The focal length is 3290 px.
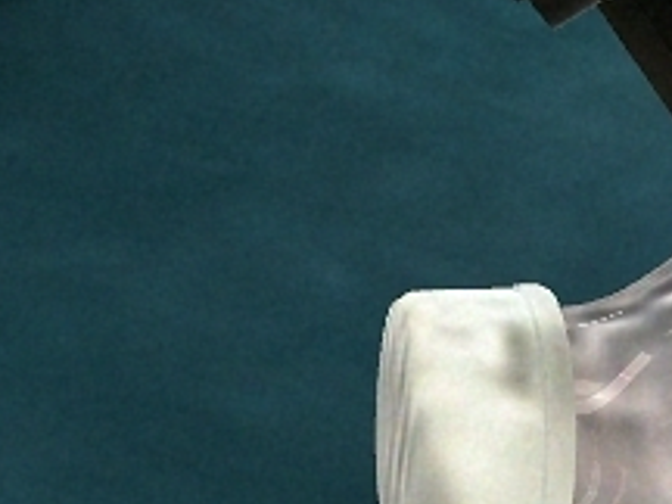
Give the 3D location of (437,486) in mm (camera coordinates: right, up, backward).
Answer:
(11, -25, -355)

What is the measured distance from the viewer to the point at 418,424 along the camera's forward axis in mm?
355

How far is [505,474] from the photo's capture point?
355mm

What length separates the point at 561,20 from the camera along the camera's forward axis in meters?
0.270

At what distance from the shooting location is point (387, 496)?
372mm

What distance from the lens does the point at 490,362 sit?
357 millimetres

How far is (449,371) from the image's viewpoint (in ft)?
1.167

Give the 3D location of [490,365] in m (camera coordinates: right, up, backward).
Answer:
(0.017, -0.012, -0.356)

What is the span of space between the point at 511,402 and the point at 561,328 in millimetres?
11

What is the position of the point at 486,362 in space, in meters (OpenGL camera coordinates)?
(0.016, -0.012, -0.357)

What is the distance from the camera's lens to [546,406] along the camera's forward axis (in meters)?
0.355

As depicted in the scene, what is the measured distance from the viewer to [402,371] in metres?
0.363

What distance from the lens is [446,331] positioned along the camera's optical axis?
35.9 cm
